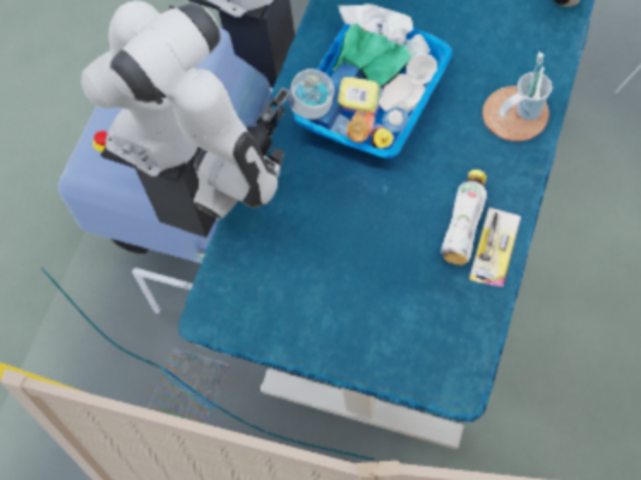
How far away does the light blue mug seen at column 525, row 112 sit from the point where this was shot, in m? Roughly is fine. 2.5
Let me know the depth of the yellow box seen at column 355, row 98. [m] Roughly is fine. 2.5
The white bottle seen at column 473, row 196 is how far from the camera, in m? Roughly is fine. 2.4
How much more distant than point column 359, row 124 is point column 461, row 432, in m? Roughly is fine. 0.6
What's the camera's distance to the green cloth seen at column 367, row 47, in m? Roughly is fine. 2.6
Which is the closer of the two, point column 122, row 244 or point column 359, row 54? point column 359, row 54
